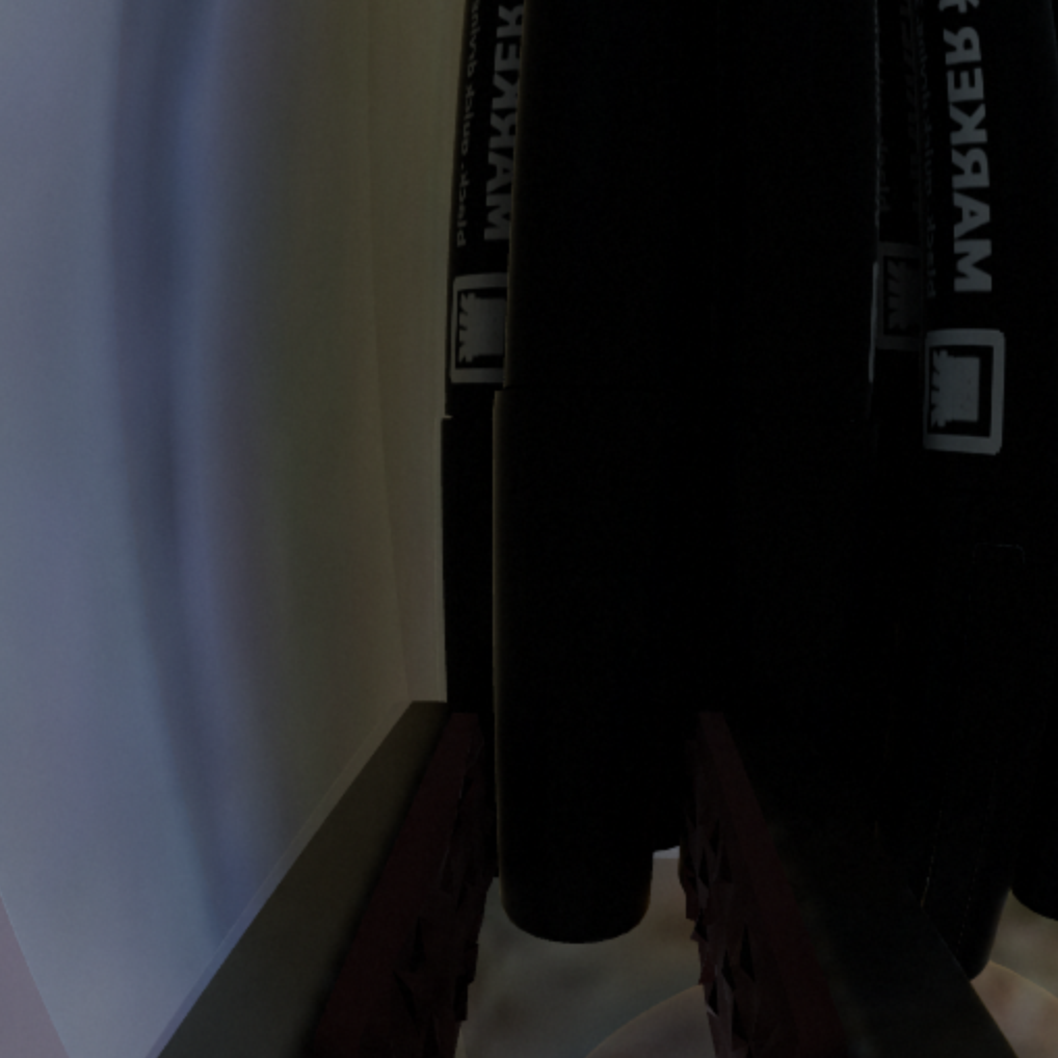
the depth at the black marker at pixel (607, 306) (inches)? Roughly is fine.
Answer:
2 in
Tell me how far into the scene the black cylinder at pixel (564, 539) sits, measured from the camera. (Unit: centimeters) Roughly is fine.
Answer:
6 cm
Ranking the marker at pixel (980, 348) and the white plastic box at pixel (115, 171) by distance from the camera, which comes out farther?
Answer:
The marker
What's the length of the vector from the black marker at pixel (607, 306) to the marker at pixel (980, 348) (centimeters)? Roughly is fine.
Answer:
3 cm
